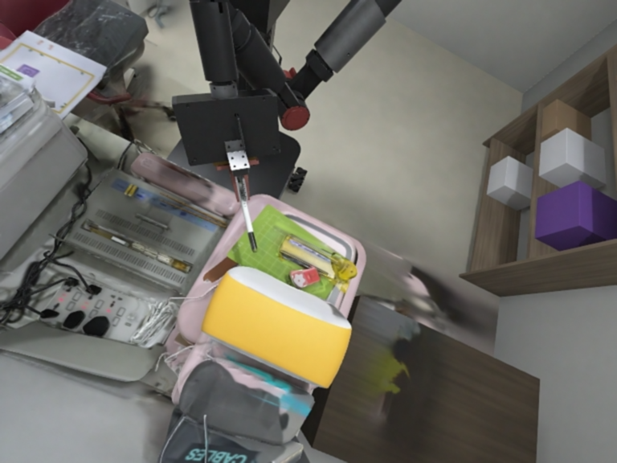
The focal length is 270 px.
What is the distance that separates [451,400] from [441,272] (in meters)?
1.013

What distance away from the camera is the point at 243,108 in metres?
0.386

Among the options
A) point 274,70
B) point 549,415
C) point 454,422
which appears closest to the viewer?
point 274,70

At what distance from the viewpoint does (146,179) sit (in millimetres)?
820

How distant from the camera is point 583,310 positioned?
54.28 inches

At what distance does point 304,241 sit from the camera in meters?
0.565

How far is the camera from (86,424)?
0.435 meters

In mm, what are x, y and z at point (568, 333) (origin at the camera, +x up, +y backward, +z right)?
(-516, -1397, 1321)

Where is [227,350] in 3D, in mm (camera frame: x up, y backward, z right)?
(-207, -478, -140)

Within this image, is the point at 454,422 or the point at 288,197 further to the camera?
the point at 288,197

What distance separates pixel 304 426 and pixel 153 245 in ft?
2.475

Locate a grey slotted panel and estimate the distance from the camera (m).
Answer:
(203, 237), 0.803 m

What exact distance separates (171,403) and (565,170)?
2.104 metres

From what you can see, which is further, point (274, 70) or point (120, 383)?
point (120, 383)

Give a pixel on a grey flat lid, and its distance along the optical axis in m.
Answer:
(93,358), 0.592 m

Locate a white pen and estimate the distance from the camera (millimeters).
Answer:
[251, 239], 474 millimeters

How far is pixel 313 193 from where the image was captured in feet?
5.837

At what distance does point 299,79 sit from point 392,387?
37.00 inches

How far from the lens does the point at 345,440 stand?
2.713 ft

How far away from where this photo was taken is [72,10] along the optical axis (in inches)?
45.64
